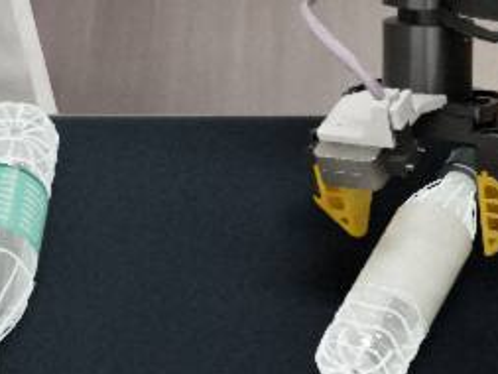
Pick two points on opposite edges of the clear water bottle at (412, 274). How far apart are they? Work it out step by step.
Actual size: about 5.3 cm
Opposite edges: (374, 251), (446, 294)
Size in pixels = sqrt((446 - 374)^2 + (294 - 251)^2) = 84 px
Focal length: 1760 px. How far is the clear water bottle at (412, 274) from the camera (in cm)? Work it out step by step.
Distance from the camera = focal length * actual size / size in pixels = 1760 * 5.3 / 84 = 111.0 cm
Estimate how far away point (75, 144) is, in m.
1.250
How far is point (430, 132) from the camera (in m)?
1.077
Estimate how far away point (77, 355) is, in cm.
112.1
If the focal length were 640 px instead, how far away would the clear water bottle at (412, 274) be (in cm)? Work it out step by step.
Distance from the camera = focal length * actual size / size in pixels = 640 * 5.3 / 84 = 40.4 cm
